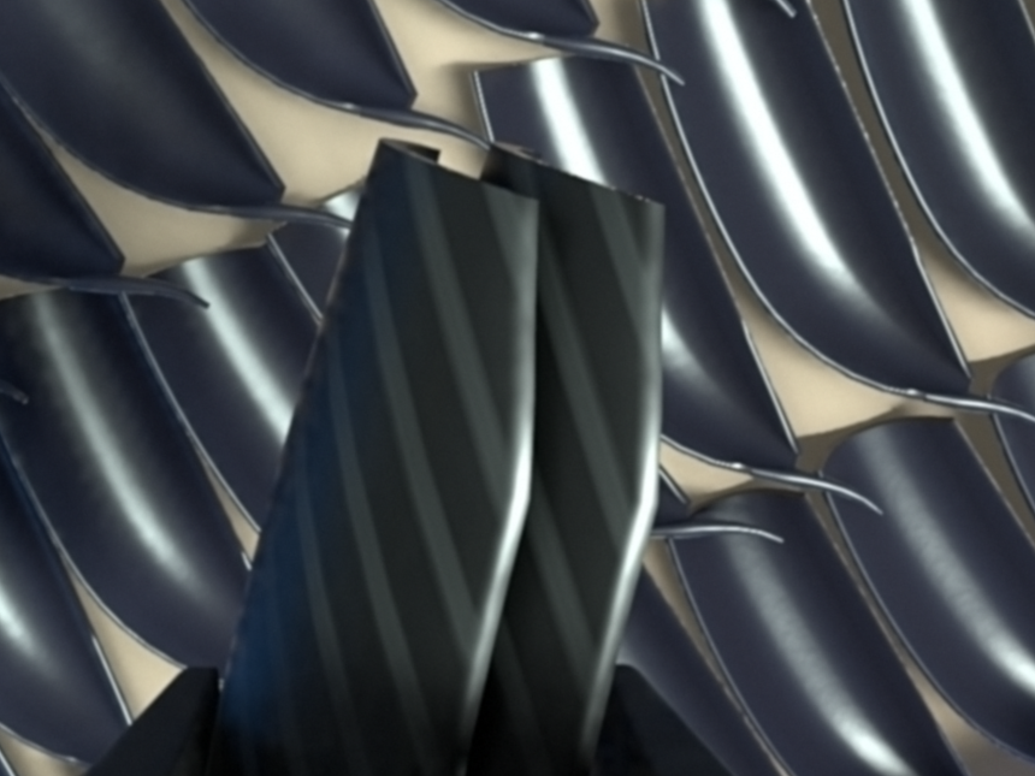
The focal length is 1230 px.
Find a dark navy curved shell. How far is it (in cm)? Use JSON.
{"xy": [835, 279], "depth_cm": 25.7}
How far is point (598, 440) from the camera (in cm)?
7.9
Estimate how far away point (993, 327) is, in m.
0.262
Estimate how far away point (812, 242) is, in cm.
25.6
